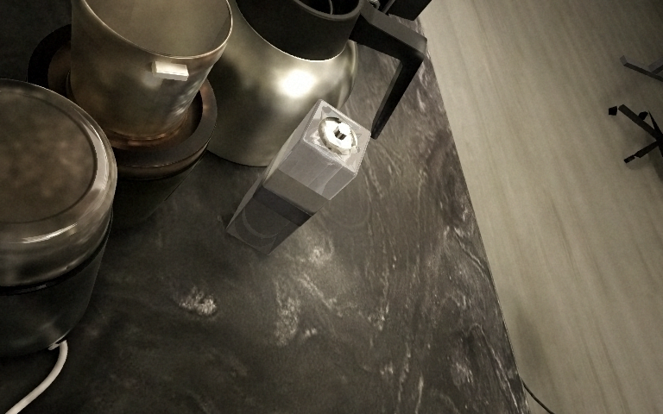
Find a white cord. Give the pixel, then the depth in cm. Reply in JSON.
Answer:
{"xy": [41, 388], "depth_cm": 30.7}

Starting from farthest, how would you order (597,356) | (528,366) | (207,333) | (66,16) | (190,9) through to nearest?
(597,356), (528,366), (66,16), (207,333), (190,9)

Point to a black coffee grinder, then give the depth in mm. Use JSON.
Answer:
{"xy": [37, 323], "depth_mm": 268}

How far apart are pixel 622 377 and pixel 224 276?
2123 mm

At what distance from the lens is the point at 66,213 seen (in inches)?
7.87

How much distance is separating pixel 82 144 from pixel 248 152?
22.9 cm

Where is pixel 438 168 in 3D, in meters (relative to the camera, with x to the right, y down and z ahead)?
(0.132, -0.048, 0.607)

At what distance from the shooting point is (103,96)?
25.7 centimetres

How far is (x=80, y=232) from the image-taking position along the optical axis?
0.205 m

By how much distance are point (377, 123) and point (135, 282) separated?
0.260m

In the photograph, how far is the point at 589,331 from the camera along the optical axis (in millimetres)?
2006

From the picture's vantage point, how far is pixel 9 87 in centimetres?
20.9

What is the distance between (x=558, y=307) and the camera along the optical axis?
1.975m

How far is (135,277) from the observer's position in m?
0.373

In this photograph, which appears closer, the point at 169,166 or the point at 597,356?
the point at 169,166

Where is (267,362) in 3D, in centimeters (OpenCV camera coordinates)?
(-5.2, 12.6, 39.4)

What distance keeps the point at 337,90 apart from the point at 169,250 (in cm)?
19.2

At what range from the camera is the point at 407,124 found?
0.614m

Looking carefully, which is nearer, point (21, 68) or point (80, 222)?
point (80, 222)

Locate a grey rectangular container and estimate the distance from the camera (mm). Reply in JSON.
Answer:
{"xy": [319, 173], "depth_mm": 329}
